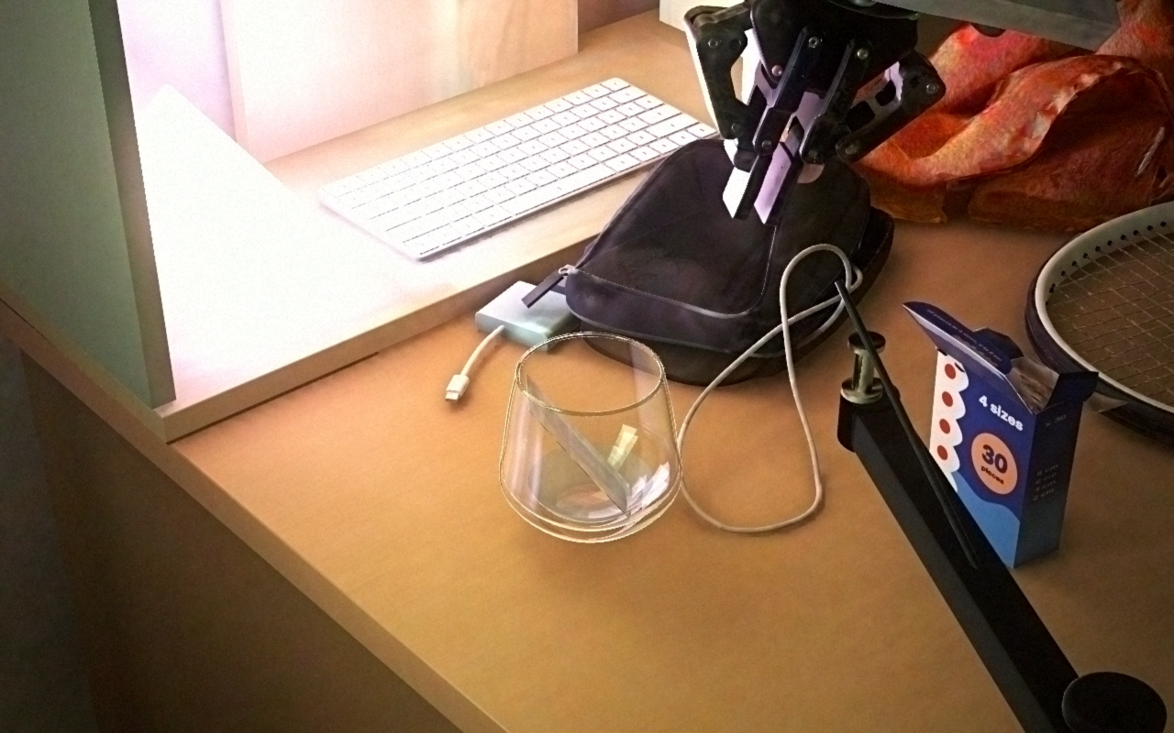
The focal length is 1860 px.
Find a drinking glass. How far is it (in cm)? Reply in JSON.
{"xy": [613, 477], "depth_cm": 94.7}
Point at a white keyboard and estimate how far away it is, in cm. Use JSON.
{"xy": [387, 198], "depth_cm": 126.8}
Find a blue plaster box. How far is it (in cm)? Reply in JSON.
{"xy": [1017, 461], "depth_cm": 94.4}
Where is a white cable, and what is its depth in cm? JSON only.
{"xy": [786, 337], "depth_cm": 104.9}
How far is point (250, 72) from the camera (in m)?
1.293
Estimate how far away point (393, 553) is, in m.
0.989
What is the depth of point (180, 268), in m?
1.206
